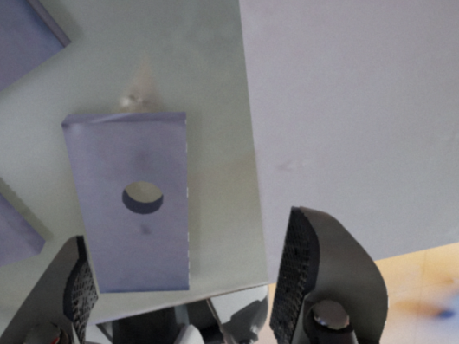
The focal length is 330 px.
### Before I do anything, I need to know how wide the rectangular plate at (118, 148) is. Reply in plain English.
The rectangular plate at (118, 148) is approximately 4.9 cm in width.

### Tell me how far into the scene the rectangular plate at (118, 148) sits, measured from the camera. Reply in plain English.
In this image, the depth of the rectangular plate at (118, 148) is roughly 13.5 cm.

